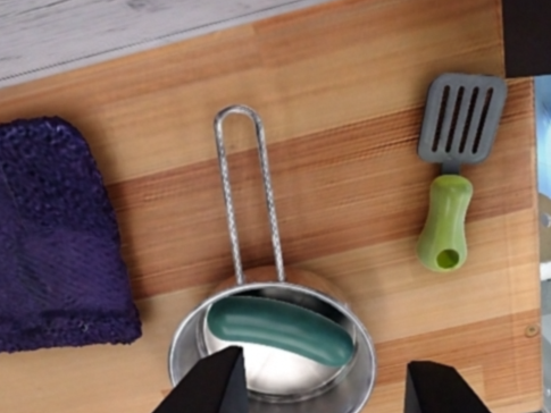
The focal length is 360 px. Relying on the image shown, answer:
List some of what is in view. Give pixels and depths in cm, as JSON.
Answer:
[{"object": "green rounded cylinder", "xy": [277, 331], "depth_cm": 16.5}, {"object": "purple folded towel", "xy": [14, 222], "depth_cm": 17.8}]

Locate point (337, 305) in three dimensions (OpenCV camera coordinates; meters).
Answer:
(0.029, 0.044, 0.152)

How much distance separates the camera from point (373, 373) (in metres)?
0.160

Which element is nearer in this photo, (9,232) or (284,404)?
(9,232)

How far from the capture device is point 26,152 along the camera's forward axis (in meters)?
0.165

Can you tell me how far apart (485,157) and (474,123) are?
1.7 centimetres

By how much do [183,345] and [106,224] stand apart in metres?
0.067

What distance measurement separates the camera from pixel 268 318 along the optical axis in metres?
0.166

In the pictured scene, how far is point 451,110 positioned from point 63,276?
192 mm

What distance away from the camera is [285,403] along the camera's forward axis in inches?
7.95

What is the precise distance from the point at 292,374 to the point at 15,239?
151mm

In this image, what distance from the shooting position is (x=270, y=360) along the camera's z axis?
198 millimetres

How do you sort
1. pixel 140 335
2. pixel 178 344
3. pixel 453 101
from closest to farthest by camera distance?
pixel 453 101 < pixel 178 344 < pixel 140 335

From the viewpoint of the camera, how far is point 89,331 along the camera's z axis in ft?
0.621

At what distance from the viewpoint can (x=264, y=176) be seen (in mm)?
141

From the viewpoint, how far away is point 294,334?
0.538 ft

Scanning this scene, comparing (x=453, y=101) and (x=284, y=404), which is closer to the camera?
(x=453, y=101)

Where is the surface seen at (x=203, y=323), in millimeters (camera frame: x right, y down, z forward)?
(-37, 64, 196)
